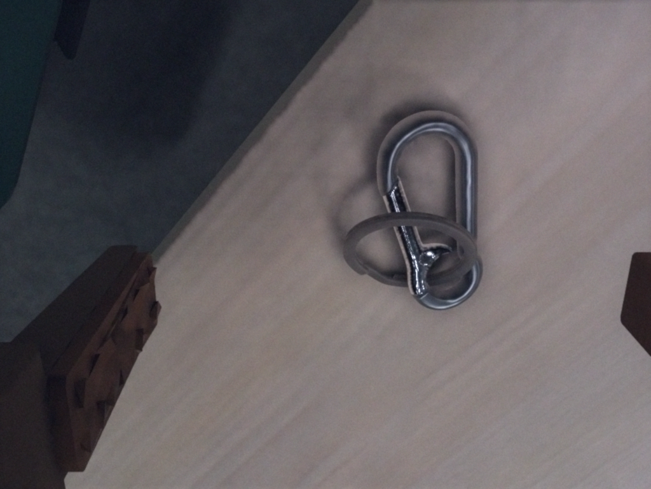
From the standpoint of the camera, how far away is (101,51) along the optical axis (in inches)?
29.59

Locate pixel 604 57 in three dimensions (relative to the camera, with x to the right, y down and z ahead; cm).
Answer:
(5.9, -3.9, 13.5)

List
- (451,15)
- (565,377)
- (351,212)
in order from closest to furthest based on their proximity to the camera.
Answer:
(451,15) < (351,212) < (565,377)

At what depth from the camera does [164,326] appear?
0.552 feet

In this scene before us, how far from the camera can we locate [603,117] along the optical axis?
0.141 metres

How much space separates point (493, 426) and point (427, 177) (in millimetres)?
81

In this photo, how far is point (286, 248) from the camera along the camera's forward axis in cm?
15.7

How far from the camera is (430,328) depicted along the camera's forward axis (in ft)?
0.554

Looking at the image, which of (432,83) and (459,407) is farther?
(459,407)

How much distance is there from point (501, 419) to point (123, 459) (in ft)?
0.367

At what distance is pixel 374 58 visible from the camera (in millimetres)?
135

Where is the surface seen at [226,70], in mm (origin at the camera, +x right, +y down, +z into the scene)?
(-117, -206, 763)

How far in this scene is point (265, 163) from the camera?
0.146m

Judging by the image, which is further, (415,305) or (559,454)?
(559,454)

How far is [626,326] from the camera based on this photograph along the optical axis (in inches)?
3.92

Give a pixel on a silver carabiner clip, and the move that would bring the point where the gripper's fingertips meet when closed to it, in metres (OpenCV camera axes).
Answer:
(465, 188), offset (0.021, -0.019, 0.043)

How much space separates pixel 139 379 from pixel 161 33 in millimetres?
646
